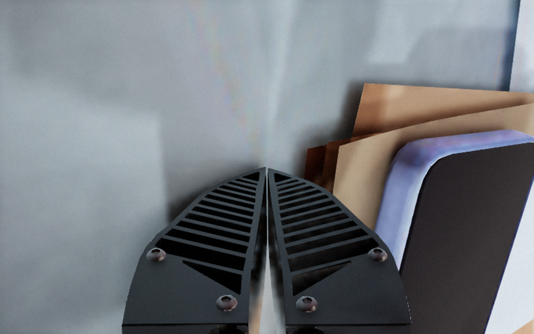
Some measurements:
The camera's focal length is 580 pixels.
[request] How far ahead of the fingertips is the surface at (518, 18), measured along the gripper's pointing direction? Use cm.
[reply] The gripper's remaining advance to be level with the surface at (518, 18) is 8.0 cm.
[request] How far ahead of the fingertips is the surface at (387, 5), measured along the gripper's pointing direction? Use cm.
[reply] The gripper's remaining advance to be level with the surface at (387, 5) is 3.5 cm.
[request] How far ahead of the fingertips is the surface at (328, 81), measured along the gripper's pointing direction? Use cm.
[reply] The gripper's remaining advance to be level with the surface at (328, 81) is 1.9 cm.
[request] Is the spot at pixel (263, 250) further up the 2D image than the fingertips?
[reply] No.
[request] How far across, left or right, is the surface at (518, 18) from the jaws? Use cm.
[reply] Taken left-right from the claw, the surface at (518, 18) is located 9.4 cm right.
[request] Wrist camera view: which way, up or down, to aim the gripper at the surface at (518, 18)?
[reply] In the wrist camera image, pointing straight at the surface at (518, 18) requires the gripper to move up.
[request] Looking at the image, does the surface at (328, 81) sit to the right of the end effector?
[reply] Yes.
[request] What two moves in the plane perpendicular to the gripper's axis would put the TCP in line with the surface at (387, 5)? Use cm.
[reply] The planar move that aligns the end effector with the surface at (387, 5) is 3.5 cm right and 4.9 cm up.
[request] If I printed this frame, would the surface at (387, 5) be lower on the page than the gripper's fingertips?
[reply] No.
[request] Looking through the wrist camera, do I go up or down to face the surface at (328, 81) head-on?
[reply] In the camera picture, the jaws need to travel toward the surface at (328, 81) by going up.
